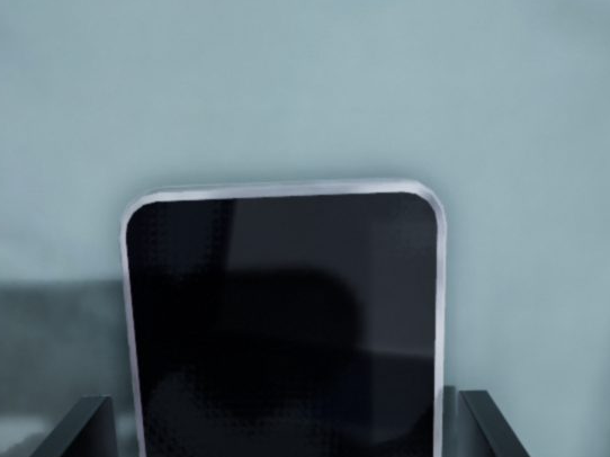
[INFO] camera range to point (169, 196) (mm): 138
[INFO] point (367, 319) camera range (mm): 144
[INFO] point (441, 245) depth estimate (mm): 141
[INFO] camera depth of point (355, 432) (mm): 150
